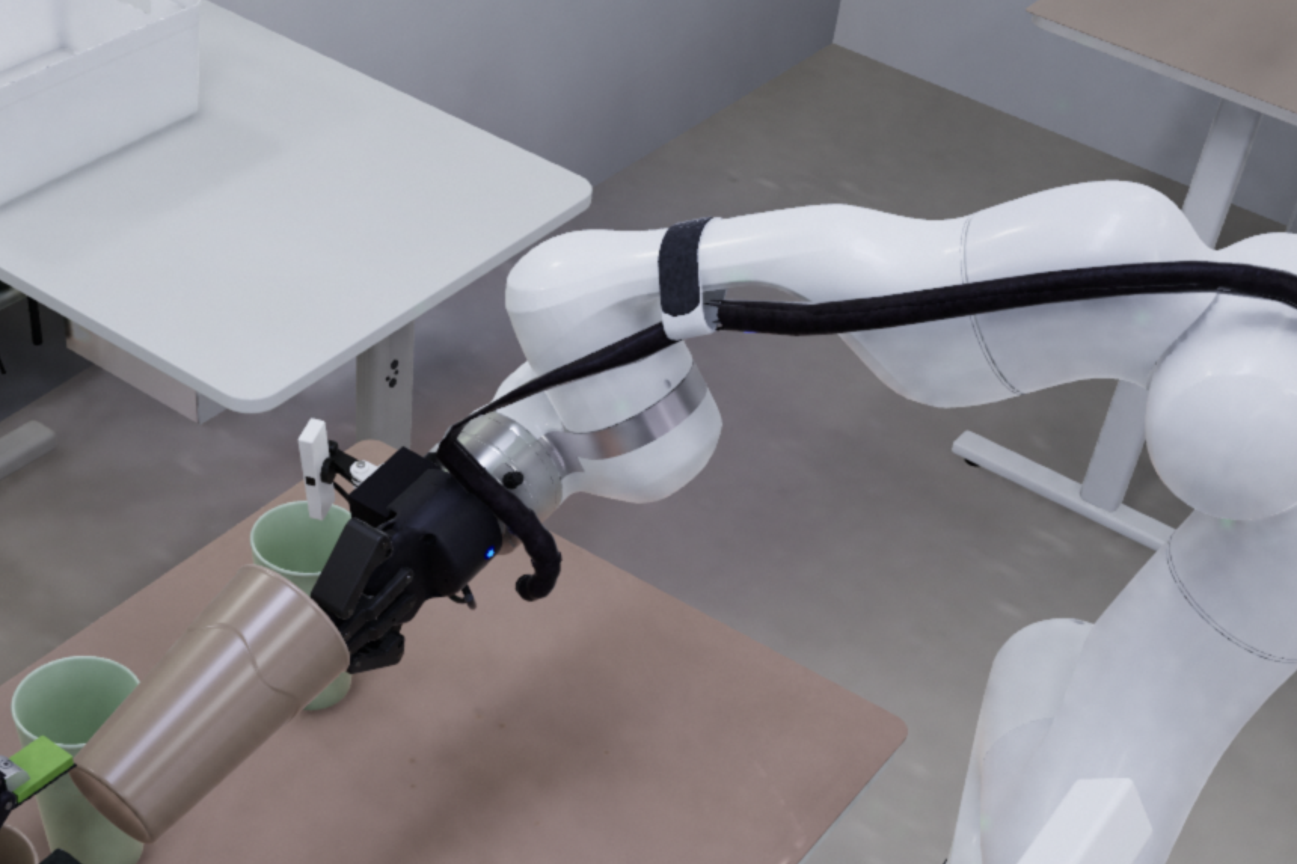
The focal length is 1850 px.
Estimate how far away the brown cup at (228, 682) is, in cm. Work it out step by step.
Actual size ≈ 17.3 cm
Edges: (99, 812), (311, 600)
Size in the image = sqrt((311 - 99)^2 + (812 - 600)^2) = 300 px
Distance = focal length * actual size / size in the image = 1850 * 17.3 / 300 = 106.7 cm
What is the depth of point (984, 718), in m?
1.297
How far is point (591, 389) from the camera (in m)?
1.177
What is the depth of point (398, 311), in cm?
194.5
